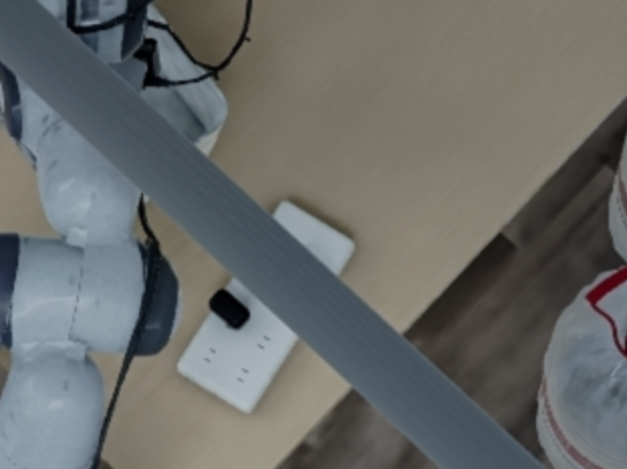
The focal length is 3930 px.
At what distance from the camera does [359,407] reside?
207.95 inches

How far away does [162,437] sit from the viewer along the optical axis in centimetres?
449.7

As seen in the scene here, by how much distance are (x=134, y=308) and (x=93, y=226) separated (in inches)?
3.61

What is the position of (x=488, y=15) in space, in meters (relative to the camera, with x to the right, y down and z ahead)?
(0.206, -0.258, 4.612)

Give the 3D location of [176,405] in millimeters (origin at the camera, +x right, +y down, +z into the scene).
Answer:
(-157, 196, 4506)

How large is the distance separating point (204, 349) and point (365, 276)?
208mm

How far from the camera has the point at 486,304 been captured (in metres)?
5.314

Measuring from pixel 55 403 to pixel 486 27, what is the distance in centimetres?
95.0

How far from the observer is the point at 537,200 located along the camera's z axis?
17.543 feet

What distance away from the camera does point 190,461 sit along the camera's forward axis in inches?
176.78

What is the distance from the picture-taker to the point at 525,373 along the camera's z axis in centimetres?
529.1

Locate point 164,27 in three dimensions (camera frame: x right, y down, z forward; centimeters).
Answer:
(-16.4, -22.8, 433.5)

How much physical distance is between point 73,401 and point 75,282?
0.386ft

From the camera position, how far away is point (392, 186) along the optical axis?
4564 millimetres

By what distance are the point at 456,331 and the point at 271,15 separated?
2.720 ft

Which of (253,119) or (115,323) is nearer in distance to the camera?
(115,323)

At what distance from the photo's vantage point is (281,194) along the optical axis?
456.3 centimetres

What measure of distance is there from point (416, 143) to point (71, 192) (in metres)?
0.767

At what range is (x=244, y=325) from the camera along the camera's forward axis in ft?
14.718
